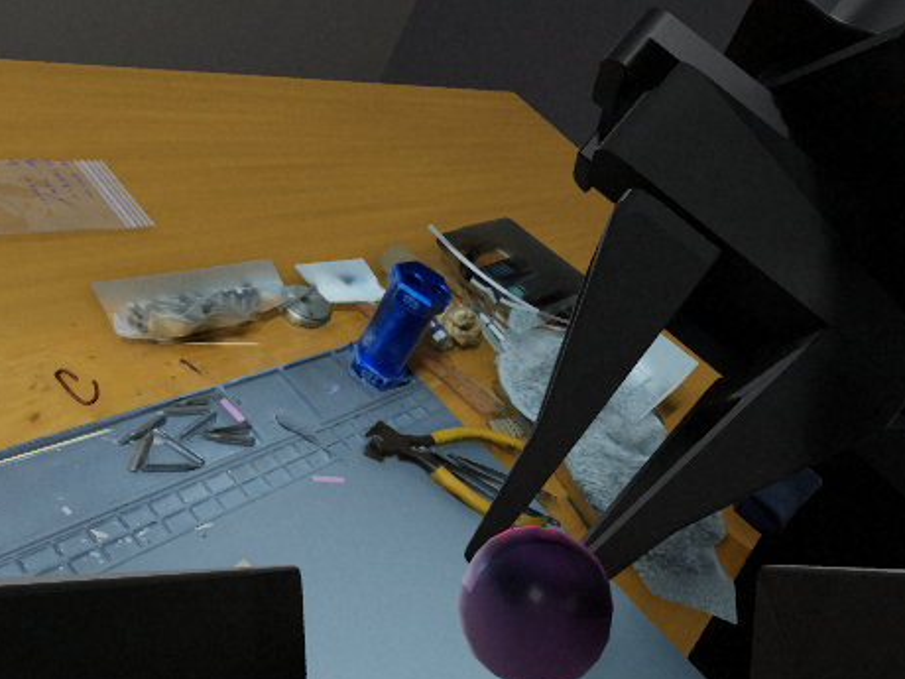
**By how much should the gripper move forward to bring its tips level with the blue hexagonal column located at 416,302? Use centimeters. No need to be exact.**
40 centimeters

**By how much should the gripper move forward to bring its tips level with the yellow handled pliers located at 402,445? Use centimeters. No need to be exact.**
39 centimeters

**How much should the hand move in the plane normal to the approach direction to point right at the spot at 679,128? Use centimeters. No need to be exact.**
Right 3 centimeters, then up 6 centimeters

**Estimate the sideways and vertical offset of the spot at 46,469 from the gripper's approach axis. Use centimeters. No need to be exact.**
Left 21 centimeters, then down 6 centimeters

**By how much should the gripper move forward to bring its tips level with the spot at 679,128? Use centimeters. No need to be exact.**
7 centimeters

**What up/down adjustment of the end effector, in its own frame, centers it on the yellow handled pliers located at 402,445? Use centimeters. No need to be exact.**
Down 8 centimeters

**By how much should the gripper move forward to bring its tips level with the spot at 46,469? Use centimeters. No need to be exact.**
27 centimeters

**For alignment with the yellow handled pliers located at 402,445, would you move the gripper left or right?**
Left

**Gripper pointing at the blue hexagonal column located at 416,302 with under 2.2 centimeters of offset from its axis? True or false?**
False

